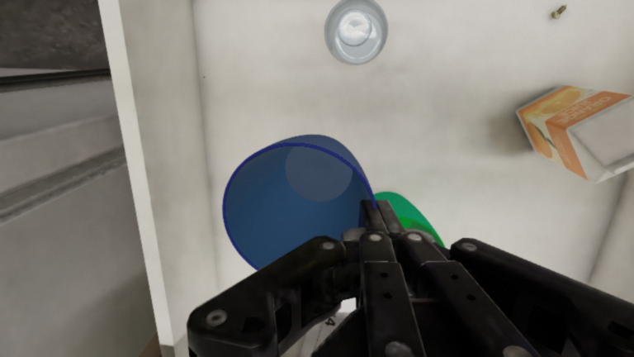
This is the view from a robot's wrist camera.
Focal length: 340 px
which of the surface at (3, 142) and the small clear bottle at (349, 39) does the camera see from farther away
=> the surface at (3, 142)
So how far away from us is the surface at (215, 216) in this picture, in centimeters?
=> 34.6 centimeters
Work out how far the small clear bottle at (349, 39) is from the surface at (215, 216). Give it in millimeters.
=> 244 millimeters
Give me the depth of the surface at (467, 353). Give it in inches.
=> 3.2 inches
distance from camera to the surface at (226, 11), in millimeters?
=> 277 millimeters
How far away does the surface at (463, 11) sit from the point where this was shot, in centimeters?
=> 25.5 centimeters
